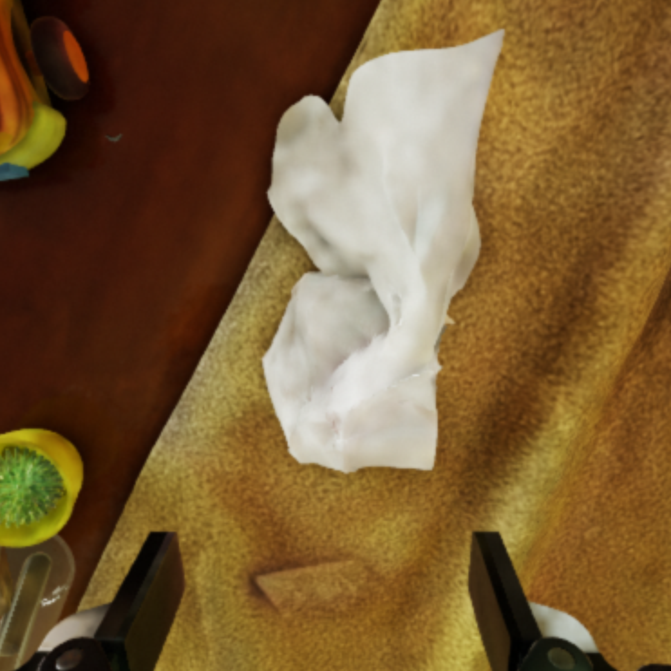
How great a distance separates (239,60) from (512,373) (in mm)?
196

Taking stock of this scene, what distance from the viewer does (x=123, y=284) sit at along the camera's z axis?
0.868 feet

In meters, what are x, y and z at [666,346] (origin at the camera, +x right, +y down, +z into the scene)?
(0.169, 0.006, 0.264)

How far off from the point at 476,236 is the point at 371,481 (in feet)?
0.447

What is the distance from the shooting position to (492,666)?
4.74 inches

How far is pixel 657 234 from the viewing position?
0.766ft

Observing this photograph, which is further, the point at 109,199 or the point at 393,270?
the point at 109,199

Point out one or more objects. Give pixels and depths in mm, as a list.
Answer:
- white napkin (364, 371): 227 mm

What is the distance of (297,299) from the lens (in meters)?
0.250

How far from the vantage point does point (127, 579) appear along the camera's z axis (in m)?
0.124

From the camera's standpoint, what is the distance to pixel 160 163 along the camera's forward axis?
0.833ft

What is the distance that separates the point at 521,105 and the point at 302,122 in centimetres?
9.9

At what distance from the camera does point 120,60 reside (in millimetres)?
245

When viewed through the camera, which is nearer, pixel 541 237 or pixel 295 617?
pixel 541 237

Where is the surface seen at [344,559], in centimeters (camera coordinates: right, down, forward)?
(0.5, 12.5, 28.2)

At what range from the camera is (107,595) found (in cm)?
29.3

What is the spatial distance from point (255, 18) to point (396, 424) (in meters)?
0.190
